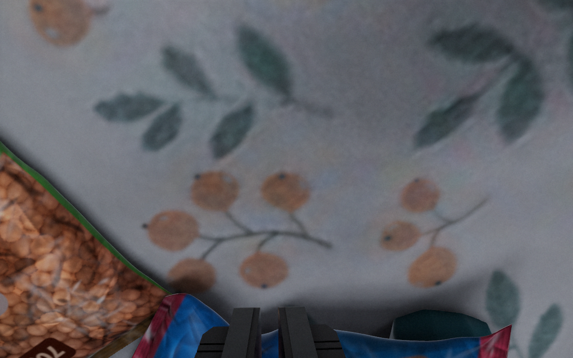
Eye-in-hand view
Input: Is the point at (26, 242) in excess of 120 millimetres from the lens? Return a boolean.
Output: true
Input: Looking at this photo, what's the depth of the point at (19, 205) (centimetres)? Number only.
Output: 22.5
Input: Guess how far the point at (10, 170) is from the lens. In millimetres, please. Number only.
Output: 224
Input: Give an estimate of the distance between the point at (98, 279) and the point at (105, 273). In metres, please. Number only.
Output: 0.004
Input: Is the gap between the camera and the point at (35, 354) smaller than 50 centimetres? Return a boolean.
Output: true
